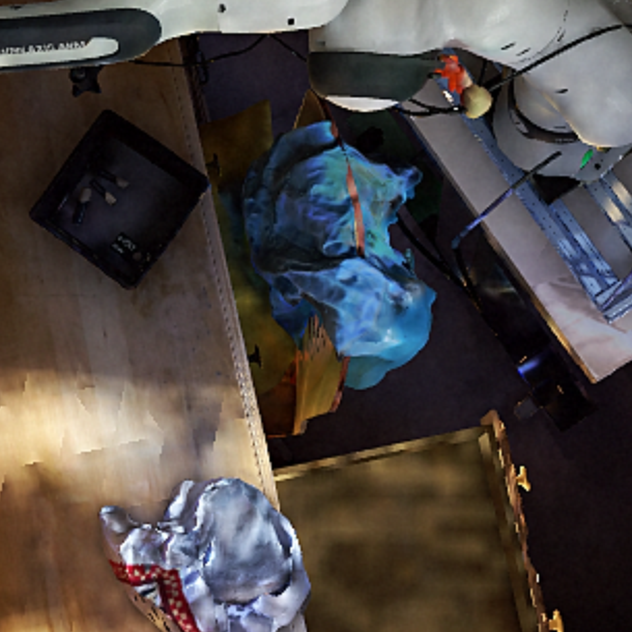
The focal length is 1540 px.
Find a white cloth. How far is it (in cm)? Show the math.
Position in the image: (197, 599)
Opposite edges: (130, 599), (298, 544)
Size in the image = sqrt((298 - 130)**2 + (599 - 544)**2) = 177 px
Physical size ~ 21.4 cm
Depth = focal length * physical size / size in the image = 1540 * 21.4 / 177 = 186.2 cm
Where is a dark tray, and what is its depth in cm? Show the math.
Position in the image: (158, 216)
Opposite edges: (79, 254), (161, 143)
Size in the image = sqrt((161 - 79)**2 + (254 - 143)**2) = 138 px
Physical size ~ 17.5 cm
Depth = focal length * physical size / size in the image = 1540 * 17.5 / 138 = 195.3 cm
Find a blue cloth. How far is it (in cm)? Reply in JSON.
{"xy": [280, 231], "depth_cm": 198.3}
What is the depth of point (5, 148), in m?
2.04
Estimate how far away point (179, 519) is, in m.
1.86
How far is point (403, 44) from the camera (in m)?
1.34
